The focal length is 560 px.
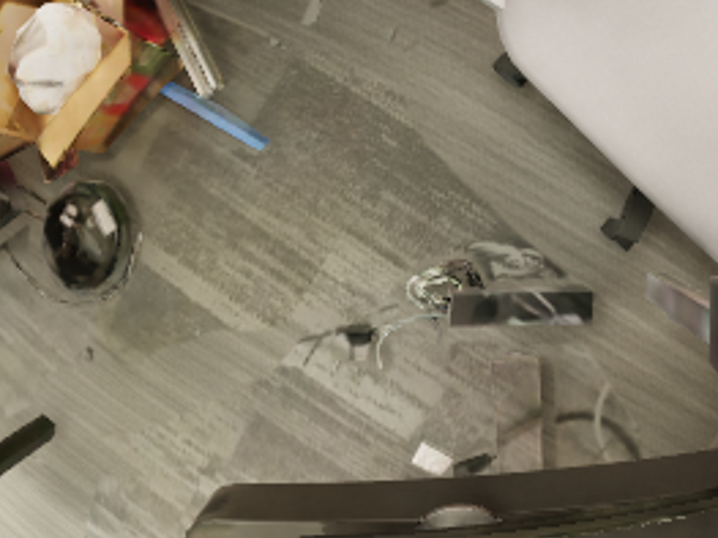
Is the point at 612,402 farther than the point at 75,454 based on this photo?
No

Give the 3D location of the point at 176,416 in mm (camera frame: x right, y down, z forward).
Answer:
(-355, 268, 999)

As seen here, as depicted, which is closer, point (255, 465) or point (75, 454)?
point (255, 465)

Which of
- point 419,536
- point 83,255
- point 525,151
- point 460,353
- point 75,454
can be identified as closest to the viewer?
point 419,536

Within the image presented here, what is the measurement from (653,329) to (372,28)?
65.8 cm

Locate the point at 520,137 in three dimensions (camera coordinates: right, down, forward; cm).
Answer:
(23.8, -20.2, 80.4)

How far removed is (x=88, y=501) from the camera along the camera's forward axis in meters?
1.09

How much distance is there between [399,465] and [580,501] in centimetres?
85.2

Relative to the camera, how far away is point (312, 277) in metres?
0.90

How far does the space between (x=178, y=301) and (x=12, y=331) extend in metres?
0.47

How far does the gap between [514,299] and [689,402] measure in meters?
0.38

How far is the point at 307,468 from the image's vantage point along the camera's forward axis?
3.137ft

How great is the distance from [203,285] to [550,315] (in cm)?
57.6

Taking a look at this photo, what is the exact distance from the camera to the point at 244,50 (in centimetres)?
87.8

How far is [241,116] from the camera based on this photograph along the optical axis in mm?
893

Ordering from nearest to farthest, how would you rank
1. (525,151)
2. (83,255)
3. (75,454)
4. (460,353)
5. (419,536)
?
1. (419,536)
2. (525,151)
3. (460,353)
4. (83,255)
5. (75,454)

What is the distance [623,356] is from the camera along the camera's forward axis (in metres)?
0.81

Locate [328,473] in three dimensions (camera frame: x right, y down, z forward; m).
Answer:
(-0.062, 0.361, 0.949)

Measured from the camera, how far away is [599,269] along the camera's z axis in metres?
0.80

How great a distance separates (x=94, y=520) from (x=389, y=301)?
0.87 m

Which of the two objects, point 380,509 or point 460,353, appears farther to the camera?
point 460,353

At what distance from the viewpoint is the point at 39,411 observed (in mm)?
1083

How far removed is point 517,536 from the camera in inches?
4.10
